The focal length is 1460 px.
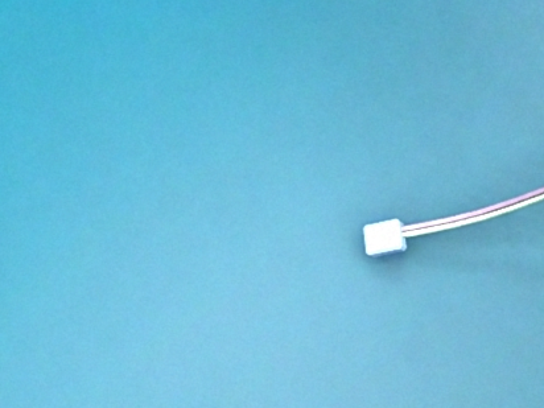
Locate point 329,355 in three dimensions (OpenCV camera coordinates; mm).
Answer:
(11, 28, 271)

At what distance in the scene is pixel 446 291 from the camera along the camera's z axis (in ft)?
0.888

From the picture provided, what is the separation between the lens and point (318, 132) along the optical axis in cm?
28.2

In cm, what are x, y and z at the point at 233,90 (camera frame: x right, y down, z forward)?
(-0.8, -2.2, 28.7)

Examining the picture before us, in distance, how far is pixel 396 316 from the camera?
271mm

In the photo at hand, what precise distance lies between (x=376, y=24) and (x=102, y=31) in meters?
0.055

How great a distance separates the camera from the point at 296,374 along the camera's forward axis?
0.271m

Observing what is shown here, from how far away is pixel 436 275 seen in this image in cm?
27.2

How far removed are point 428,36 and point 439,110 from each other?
0.049 ft

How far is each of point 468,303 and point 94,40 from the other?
0.091 m

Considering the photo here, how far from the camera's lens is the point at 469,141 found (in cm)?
27.7

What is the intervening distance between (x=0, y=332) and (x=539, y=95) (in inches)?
4.42

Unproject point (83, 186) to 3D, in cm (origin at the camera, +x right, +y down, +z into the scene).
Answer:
(-3.7, -0.3, 28.7)

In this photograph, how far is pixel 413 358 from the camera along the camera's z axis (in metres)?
0.268

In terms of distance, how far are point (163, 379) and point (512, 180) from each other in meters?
0.075

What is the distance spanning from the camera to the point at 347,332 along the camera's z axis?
27.1 cm

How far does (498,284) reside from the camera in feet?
0.884
